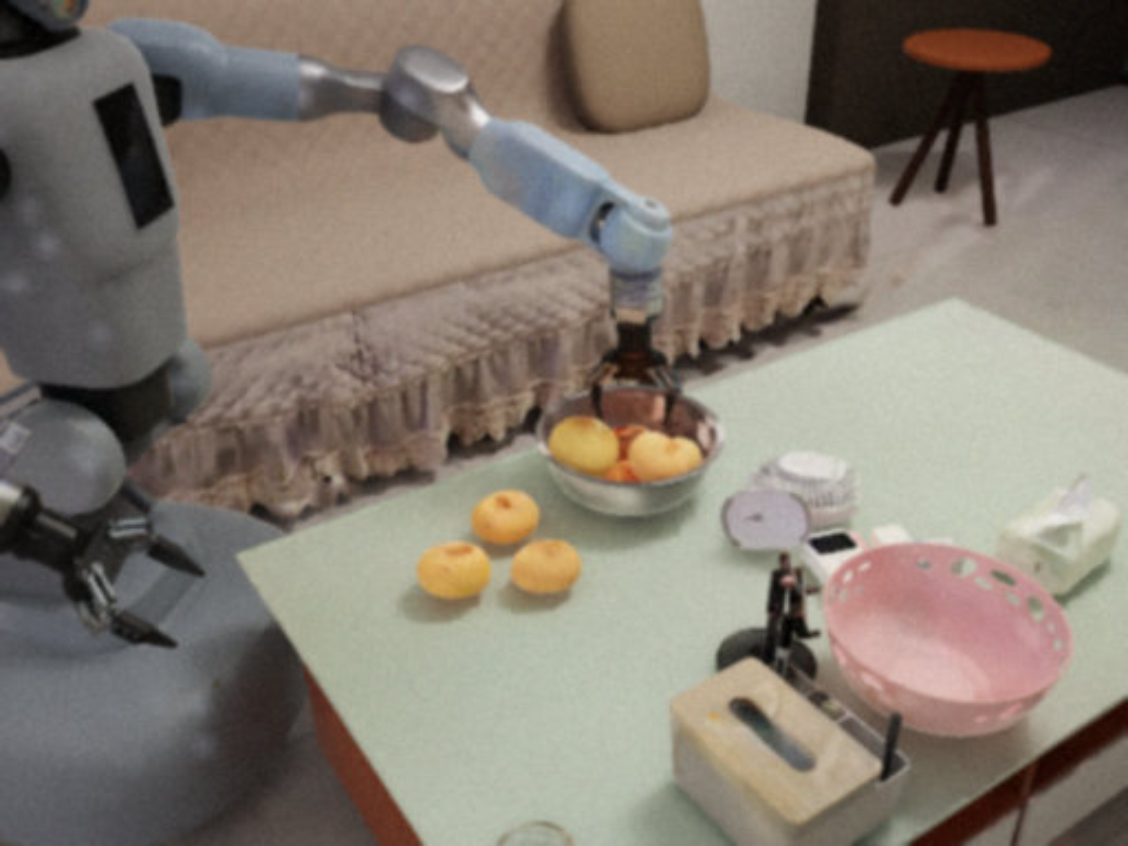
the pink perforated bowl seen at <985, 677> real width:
0.26 m
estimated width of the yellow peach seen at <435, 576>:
0.09 m
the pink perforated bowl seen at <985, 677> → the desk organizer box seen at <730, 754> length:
0.38 m
